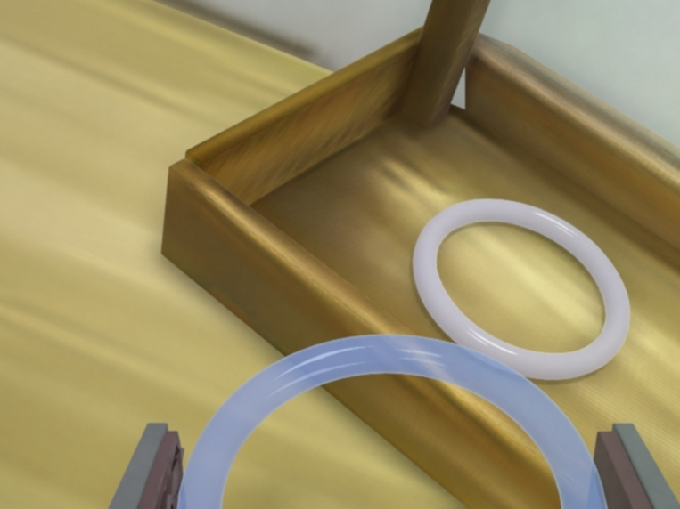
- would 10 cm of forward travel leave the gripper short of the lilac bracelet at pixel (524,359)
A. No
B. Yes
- A. No
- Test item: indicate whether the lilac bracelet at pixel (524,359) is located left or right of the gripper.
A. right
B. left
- A. right
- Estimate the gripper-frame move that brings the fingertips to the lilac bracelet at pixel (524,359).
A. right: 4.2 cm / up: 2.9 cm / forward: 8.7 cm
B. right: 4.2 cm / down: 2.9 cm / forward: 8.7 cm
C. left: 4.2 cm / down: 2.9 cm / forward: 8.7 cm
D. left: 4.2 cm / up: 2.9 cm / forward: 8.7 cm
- B. right: 4.2 cm / down: 2.9 cm / forward: 8.7 cm
